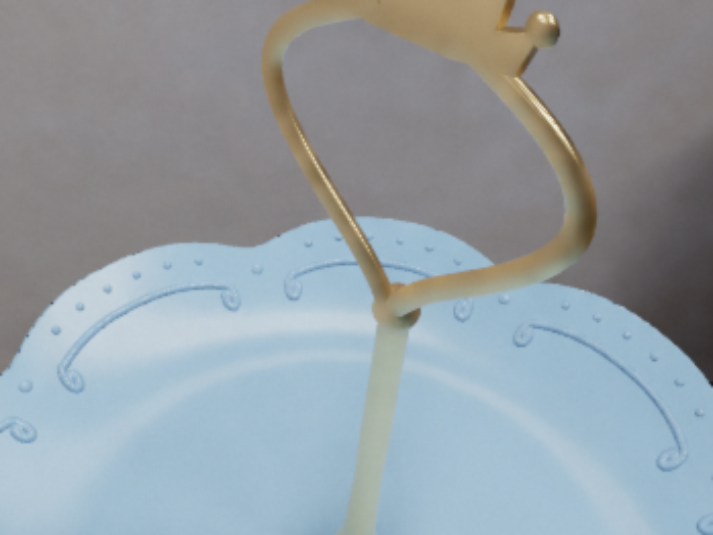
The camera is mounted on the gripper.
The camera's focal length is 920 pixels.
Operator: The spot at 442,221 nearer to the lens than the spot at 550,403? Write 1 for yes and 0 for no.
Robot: 0
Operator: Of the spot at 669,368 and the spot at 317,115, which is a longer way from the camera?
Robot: the spot at 317,115
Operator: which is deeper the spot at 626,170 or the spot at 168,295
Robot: the spot at 626,170
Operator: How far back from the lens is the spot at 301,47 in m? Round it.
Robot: 0.34 metres
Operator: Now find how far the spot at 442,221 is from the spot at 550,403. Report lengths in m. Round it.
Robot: 0.21 metres
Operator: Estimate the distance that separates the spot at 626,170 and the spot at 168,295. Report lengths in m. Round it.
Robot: 0.25 metres
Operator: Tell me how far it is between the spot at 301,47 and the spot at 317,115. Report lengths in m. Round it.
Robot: 0.03 metres
